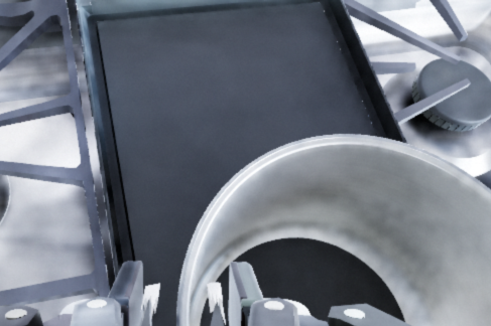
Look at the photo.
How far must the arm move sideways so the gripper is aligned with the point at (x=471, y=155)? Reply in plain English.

Probably 10.6 in right.

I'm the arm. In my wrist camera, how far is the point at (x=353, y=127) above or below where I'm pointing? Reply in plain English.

Move 2.0 in up.

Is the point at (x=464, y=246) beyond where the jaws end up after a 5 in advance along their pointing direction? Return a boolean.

false

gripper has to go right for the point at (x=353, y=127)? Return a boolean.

true

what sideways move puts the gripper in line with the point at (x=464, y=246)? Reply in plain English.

Best guess: 5.6 in right.

